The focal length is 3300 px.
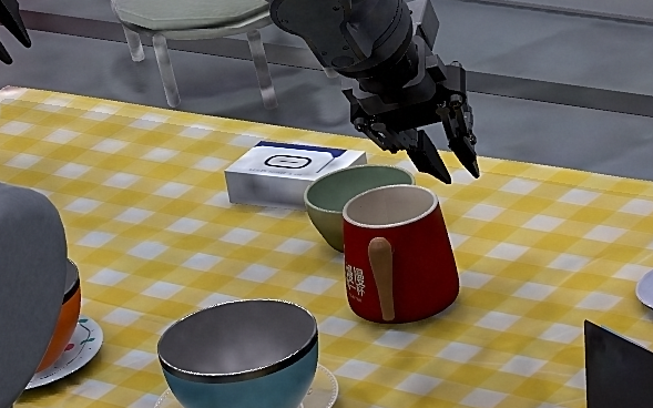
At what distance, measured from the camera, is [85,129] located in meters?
3.09

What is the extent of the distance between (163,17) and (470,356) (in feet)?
4.74

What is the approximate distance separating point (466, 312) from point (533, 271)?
0.268ft

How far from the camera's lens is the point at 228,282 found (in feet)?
9.01

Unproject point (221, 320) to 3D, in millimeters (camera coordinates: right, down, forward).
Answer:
(-82, 91, 2551)

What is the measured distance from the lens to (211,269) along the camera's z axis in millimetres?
2770

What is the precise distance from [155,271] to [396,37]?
47.4 centimetres

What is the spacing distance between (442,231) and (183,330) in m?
0.23

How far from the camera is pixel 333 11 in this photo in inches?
90.75

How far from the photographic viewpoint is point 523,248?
271.7 centimetres

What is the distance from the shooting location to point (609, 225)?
8.965 ft

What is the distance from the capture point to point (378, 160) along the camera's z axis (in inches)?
115.19

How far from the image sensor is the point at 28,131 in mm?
3106

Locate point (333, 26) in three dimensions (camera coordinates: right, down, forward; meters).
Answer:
(0.005, -0.125, 2.319)
